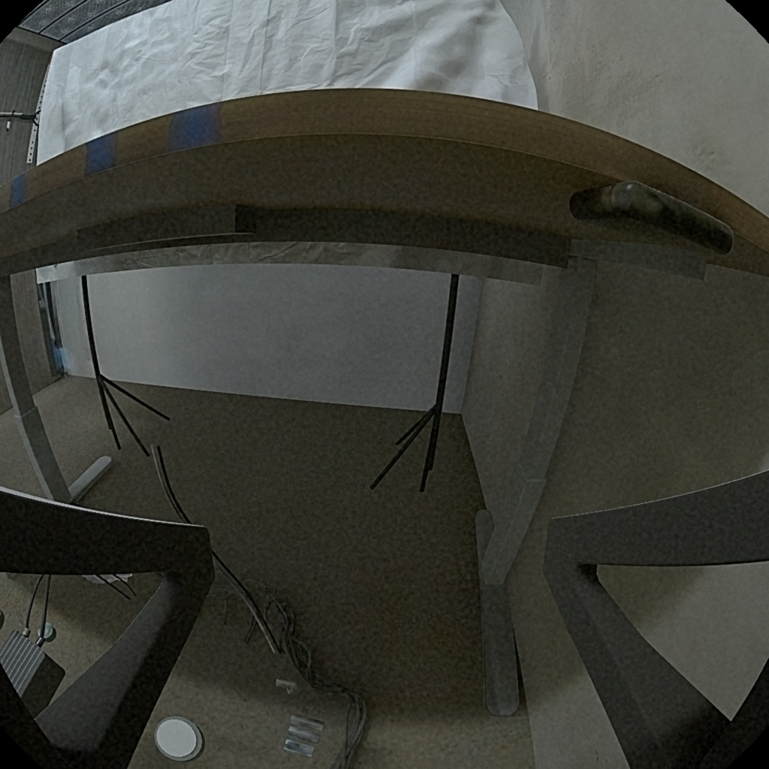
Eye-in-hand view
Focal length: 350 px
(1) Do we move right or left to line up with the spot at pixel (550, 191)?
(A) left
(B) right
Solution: B
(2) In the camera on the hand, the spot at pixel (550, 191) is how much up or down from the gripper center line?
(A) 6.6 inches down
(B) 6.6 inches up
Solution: B
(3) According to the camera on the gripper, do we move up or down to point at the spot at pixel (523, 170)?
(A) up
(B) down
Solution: A
